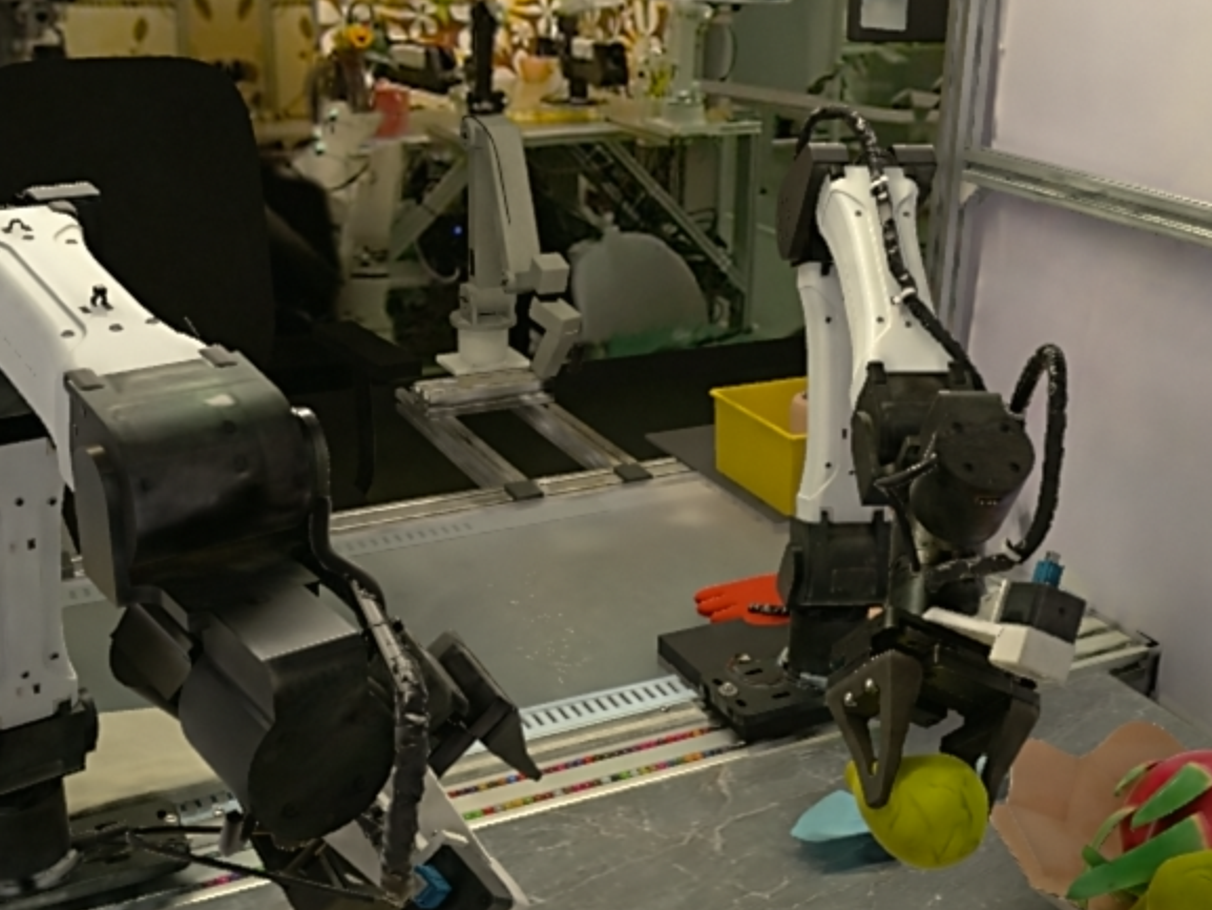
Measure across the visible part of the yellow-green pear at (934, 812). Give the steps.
Actual size: about 6.7 cm
Edge pixels: (859, 812), (987, 812)
Size in pixels = 987 - 859 = 128 px
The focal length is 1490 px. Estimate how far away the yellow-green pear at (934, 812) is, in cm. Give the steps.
Distance = focal length * actual size / size in pixels = 1490 * 6.7 / 128 = 78.0 cm
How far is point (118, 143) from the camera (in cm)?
231.1
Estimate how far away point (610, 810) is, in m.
1.053
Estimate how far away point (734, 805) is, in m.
1.063
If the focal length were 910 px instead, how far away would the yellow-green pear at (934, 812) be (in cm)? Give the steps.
Distance = focal length * actual size / size in pixels = 910 * 6.7 / 128 = 47.6 cm
